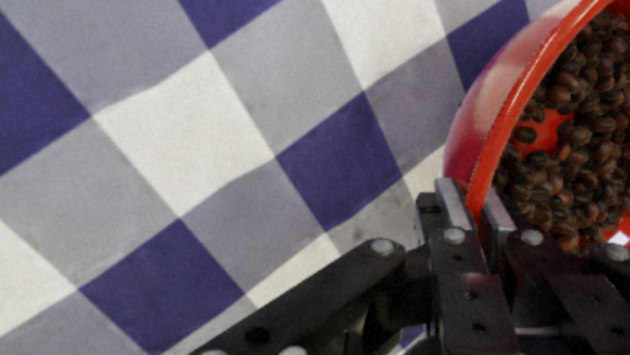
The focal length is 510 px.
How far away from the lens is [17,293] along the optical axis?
173 millimetres

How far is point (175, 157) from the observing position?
0.577ft

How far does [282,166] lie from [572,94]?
0.11 metres

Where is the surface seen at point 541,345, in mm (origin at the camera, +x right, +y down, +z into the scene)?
(41, 30, 89)

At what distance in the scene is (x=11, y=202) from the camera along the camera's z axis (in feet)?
0.53

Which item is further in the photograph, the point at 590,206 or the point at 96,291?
the point at 590,206

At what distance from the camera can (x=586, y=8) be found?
129mm

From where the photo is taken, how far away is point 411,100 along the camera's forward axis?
20.4cm

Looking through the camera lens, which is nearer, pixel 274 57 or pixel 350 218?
pixel 274 57

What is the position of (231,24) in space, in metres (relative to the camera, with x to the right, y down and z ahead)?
(-0.026, -0.049, 0.167)

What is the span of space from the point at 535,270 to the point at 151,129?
12.2 centimetres

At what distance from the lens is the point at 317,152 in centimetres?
19.6

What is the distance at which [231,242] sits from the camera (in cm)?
19.6

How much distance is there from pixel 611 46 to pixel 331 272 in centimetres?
15.2

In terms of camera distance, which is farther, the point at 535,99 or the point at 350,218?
the point at 350,218

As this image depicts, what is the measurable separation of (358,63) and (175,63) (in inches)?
2.53

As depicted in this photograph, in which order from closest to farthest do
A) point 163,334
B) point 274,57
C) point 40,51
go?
point 40,51
point 274,57
point 163,334

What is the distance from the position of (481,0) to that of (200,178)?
0.13 meters

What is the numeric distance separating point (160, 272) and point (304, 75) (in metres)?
0.09

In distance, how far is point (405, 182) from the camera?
0.22 m

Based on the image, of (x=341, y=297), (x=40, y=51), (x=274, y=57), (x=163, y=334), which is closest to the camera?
(x=341, y=297)

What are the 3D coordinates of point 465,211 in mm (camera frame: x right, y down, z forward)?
(41, 9, 138)

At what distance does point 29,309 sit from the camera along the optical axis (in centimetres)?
17.6
